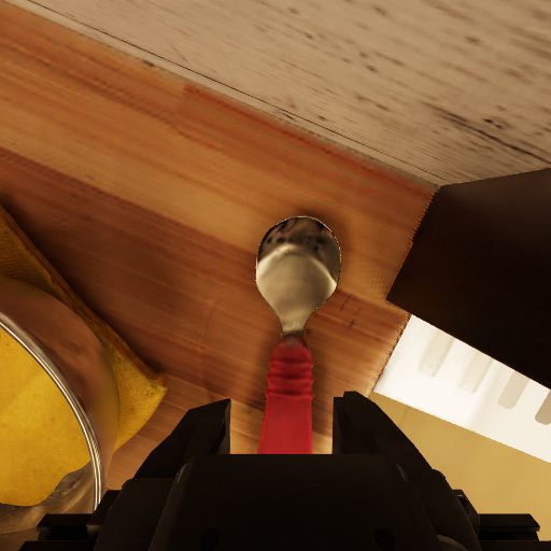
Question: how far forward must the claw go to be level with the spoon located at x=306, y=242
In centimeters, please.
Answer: 3.6 cm.

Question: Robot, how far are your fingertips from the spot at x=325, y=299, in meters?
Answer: 0.054 m.

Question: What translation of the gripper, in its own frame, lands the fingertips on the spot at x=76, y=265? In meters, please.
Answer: Left by 0.080 m, up by 0.044 m and forward by 0.044 m.

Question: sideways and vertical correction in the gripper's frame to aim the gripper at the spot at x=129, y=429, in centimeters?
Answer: Left by 5.8 cm and down by 1.7 cm.

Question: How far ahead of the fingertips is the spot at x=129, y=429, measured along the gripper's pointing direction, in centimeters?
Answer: 3.0 cm.

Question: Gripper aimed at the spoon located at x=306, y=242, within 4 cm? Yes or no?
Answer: No.

